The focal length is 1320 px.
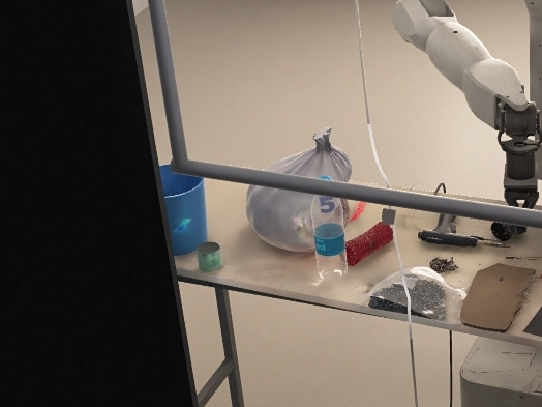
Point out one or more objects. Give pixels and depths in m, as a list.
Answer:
- clear plastic water bottle (328, 269): 2.726 m
- black soldering gun (449, 234): 2.808 m

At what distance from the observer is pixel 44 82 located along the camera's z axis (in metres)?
2.652

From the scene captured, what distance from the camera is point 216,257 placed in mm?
2810

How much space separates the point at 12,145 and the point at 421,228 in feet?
2.942

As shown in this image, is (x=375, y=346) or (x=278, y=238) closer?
(x=278, y=238)

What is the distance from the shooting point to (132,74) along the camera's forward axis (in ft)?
8.351

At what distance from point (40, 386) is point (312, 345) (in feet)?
3.129

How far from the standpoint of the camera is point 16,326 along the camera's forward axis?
3.064m

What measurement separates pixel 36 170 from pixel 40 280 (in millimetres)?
292

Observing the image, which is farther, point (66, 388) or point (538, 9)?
point (66, 388)

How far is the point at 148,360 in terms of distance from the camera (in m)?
2.928

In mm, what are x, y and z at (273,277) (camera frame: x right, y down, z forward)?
(5, 154, 2780)

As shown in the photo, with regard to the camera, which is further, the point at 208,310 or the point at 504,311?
the point at 208,310

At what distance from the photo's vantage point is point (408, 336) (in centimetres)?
380.7

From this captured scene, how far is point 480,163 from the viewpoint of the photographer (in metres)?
4.651

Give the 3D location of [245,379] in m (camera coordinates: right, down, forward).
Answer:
(-0.071, 0.493, 3.705)

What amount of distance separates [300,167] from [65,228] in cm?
52.1

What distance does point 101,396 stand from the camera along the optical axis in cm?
305.5
